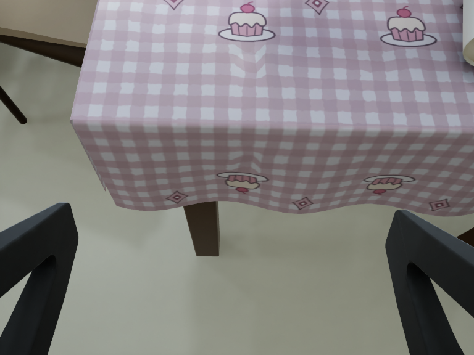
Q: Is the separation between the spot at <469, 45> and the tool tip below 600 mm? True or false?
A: True.
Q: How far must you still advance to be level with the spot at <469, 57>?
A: 303 mm or so.
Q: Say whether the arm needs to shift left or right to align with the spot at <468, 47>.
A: I'm going with right.
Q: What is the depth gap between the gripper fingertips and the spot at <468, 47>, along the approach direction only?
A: That'd be 297 mm.
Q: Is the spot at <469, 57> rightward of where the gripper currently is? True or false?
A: True.
